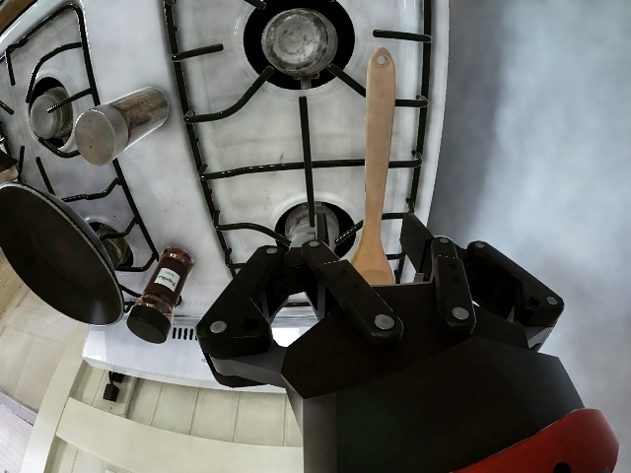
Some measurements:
### The stove grate @ [202, 175] vs. the paprika bottle @ [176, 264] — which is nearer the gripper?
Closer one's the stove grate.

### Which way should the end effector shift to line up with the spice bottle @ [150, 101], left or right?
Left for the spice bottle @ [150, 101].

### Work out whether, in its camera frame, the gripper shifts up or down to point straight at the wooden spatula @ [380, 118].
Shift up.

### vertical offset of the spice bottle @ [150, 101] from the tool axis in the gripper frame?
That's 8.9cm up, gripper frame.

### Need the vertical delta between the gripper's pointing axis and the spot at [51, 246] in end-effector coordinates.
Nudge it 7.3cm down.

### Need to know: does aligning with the wooden spatula require a leftward move of the jaws?
No.

